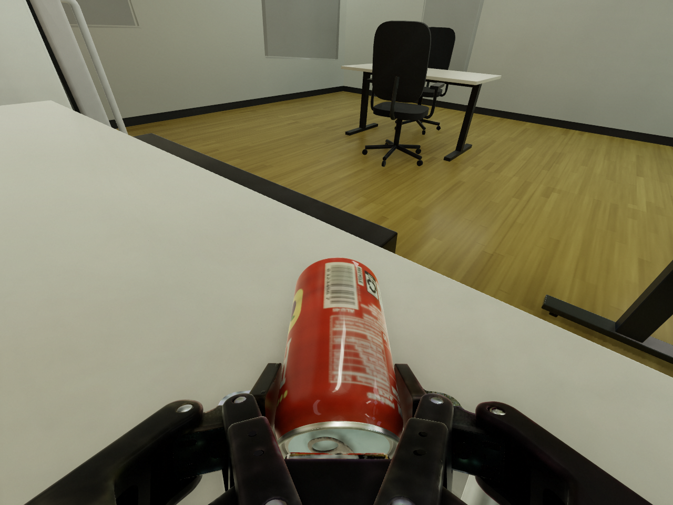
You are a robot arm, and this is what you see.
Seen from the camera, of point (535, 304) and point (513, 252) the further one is point (513, 252).
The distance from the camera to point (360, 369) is 5 inches.
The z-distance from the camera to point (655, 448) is 6 inches.
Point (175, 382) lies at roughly 7 inches from the camera.
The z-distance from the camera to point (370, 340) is 5 inches.
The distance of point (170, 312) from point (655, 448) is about 12 inches.
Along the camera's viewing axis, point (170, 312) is 9 inches out.
